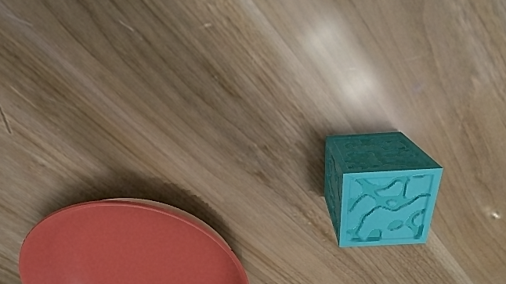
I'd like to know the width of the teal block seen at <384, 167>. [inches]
Somewhere near 2.9 inches.
